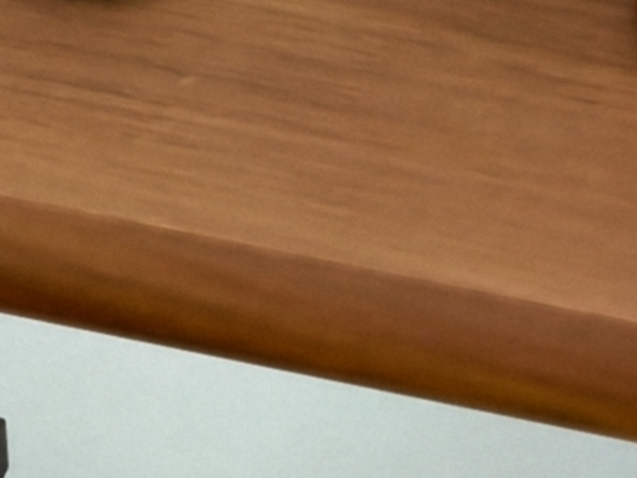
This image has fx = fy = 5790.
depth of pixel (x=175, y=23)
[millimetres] From where the picture was taken, pixel (x=175, y=23) is about 965 millimetres away.
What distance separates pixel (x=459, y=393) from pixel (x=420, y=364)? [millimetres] Measured point to point, pixel (x=459, y=393) and pixel (x=420, y=364) are 8 millimetres apart.
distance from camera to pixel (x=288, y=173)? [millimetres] Pixel (x=288, y=173) appears at a camera distance of 938 millimetres.
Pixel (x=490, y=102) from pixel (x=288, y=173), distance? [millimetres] Pixel (x=288, y=173) lies at a distance from pixel (x=490, y=102) of about 37 millimetres.
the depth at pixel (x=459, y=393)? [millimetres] Pixel (x=459, y=393) lies at roughly 922 millimetres from the camera.
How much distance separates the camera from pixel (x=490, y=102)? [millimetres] The distance between the lens and pixel (x=490, y=102) is 951 millimetres.
